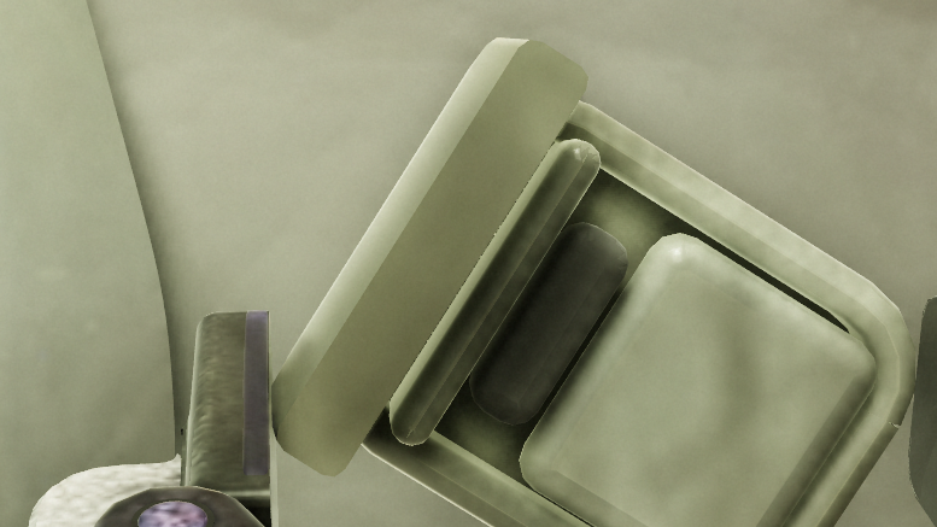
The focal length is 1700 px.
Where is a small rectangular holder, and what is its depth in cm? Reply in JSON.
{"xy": [645, 422], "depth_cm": 15.9}
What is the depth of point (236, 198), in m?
0.208
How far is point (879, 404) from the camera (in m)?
0.160
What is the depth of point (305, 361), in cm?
15.2
